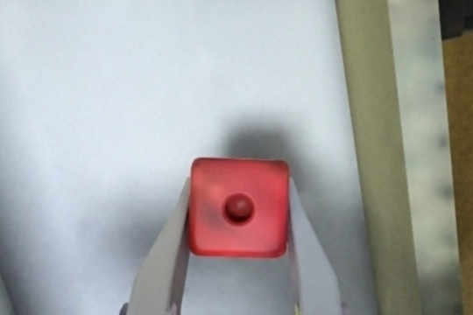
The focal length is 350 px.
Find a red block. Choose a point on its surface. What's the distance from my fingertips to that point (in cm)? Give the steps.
Where the fingertips would meet: pixel (240, 189), depth ≈ 14.6 cm
Red block: pixel (228, 210), depth ≈ 12.8 cm
Ahead = object depth - fingertip depth = 12.8 - 14.6 = -1.8 cm
Right of the fingertips ≈ -0.4 cm
Down from the fingertips ≈ 0.6 cm
Straight-line distance = sqrt(ahead^2 + right^2 + down^2) = sqrt((-1.8)^2 + (-0.4)^2 + 0.6^2) = 1.9 cm
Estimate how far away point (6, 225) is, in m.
0.196
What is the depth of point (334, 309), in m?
0.097
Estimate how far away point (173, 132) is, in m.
0.186
